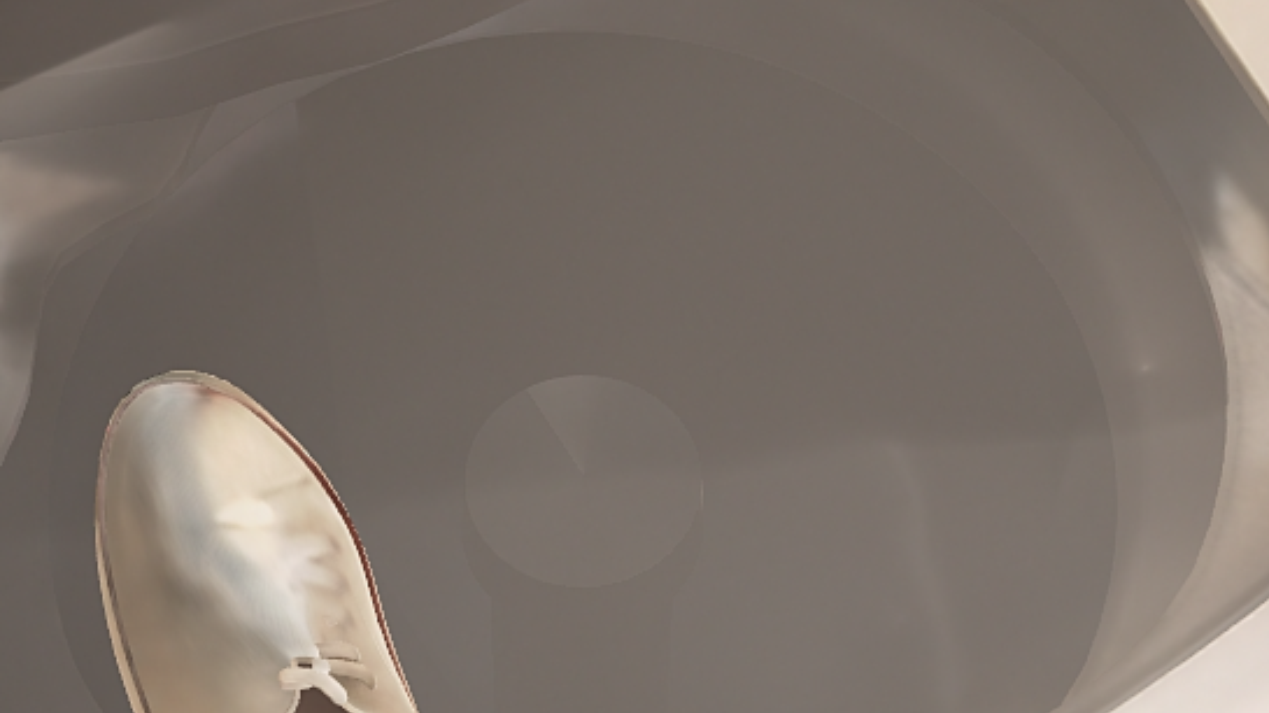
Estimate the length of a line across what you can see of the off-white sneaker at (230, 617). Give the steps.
Actual span ≈ 7.8 cm
Opposite edges: (119, 665), (367, 559)
Apparent span = √((367 − 119)² + (665 − 559)²) = 270 px
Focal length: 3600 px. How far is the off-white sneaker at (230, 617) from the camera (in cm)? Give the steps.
Depth = focal length × actual span ÷ apparent span = 3600 × 7.8 ÷ 270 = 104.0 cm
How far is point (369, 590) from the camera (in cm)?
106.0
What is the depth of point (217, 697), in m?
1.01
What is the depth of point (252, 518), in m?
1.04
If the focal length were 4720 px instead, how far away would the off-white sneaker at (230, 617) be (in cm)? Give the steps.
Depth = focal length × actual span ÷ apparent span = 4720 × 7.8 ÷ 270 = 136.4 cm
